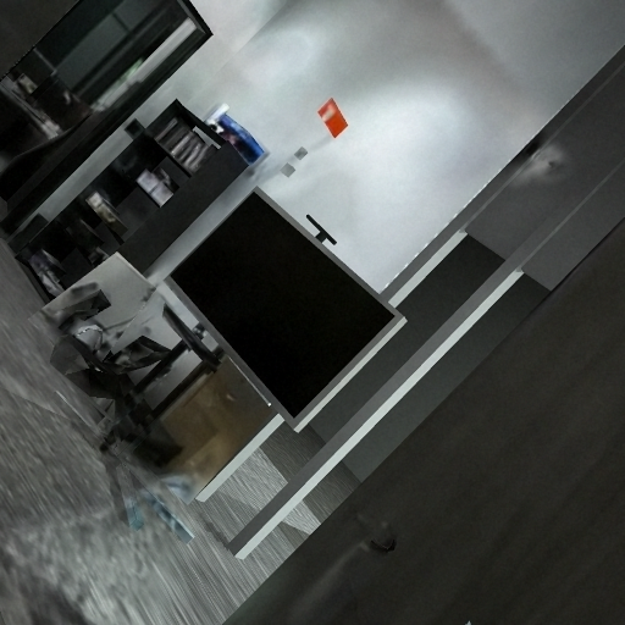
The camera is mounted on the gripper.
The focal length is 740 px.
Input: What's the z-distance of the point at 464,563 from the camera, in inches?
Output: around 48 in
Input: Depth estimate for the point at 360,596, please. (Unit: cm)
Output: around 127 cm
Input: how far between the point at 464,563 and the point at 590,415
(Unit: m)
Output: around 0.32 m
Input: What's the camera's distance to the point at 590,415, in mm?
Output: around 1240 mm
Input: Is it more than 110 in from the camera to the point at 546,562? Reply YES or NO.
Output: NO
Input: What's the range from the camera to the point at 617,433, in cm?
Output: around 121 cm
